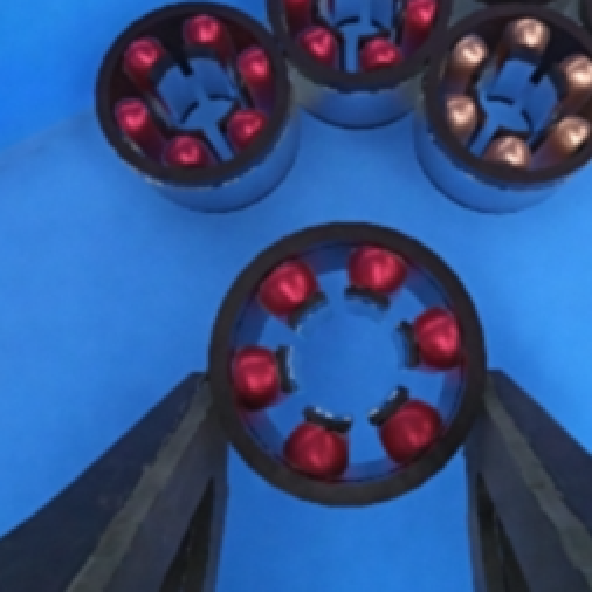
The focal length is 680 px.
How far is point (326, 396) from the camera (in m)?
0.133
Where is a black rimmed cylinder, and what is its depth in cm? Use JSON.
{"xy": [274, 284], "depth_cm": 8.7}
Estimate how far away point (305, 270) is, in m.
0.089
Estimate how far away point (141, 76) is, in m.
0.124
